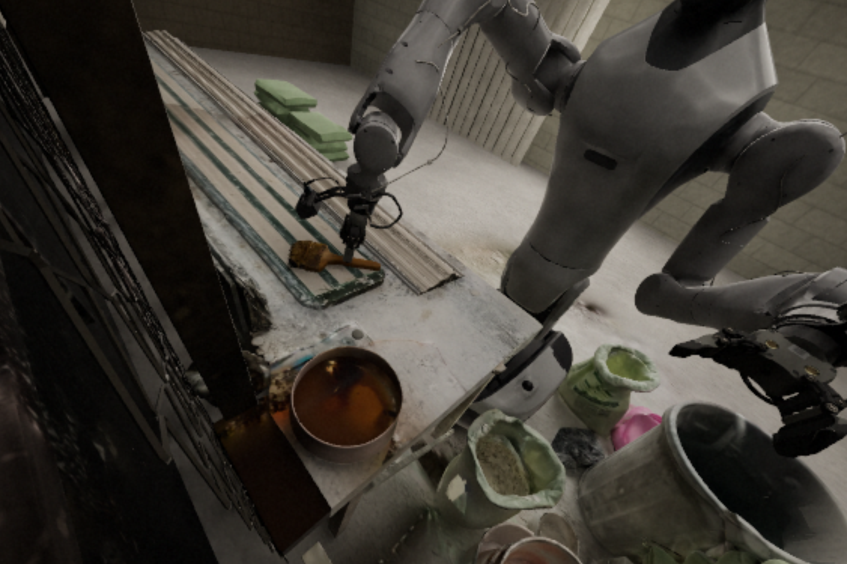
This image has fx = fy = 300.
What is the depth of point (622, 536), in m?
1.128
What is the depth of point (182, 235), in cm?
24.7
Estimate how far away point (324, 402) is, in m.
0.468
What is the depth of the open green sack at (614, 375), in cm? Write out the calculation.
Real size: about 45.3 cm
Edge pixels: (577, 416), (638, 350)
Size in pixels = sqrt((638 - 577)^2 + (416 - 350)^2) = 90 px
Depth = focal length * real size / size in pixels = 300 * 45.3 / 90 = 151.0 cm
